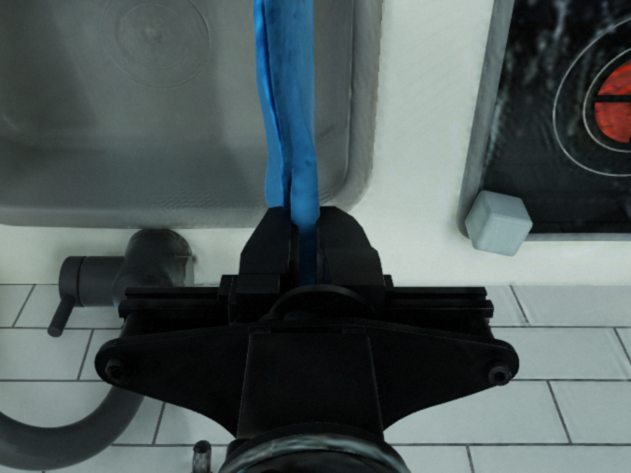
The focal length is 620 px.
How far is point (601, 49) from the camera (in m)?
0.29
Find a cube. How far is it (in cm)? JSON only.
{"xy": [500, 222], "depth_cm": 32.2}
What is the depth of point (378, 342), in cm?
14.8
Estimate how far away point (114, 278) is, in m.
0.34
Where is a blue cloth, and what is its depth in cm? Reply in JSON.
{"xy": [293, 23], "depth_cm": 19.1}
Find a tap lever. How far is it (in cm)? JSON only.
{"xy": [67, 283], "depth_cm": 33.8}
